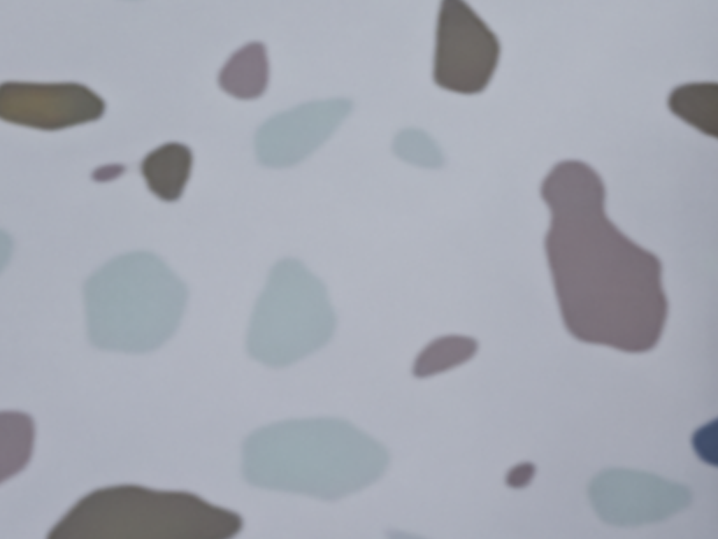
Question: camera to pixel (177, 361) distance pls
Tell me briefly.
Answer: Approximately 56 cm.

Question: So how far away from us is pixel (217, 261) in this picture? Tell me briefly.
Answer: The depth is 57 cm.

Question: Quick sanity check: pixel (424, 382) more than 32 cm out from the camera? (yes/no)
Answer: Yes

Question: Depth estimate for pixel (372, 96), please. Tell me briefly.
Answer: Around 58 cm.

